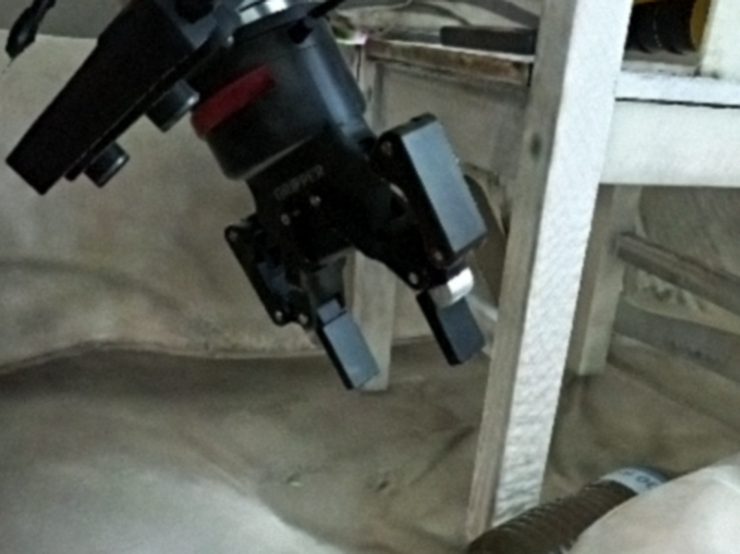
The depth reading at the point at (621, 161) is 0.41 metres.
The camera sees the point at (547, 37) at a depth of 0.39 metres.
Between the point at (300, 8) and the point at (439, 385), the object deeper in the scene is the point at (439, 385).
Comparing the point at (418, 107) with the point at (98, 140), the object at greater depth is the point at (418, 107).
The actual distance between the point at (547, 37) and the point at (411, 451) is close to 0.32 metres.
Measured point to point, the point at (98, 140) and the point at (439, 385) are 0.48 metres apart.
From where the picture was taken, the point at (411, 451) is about 0.60 metres away.
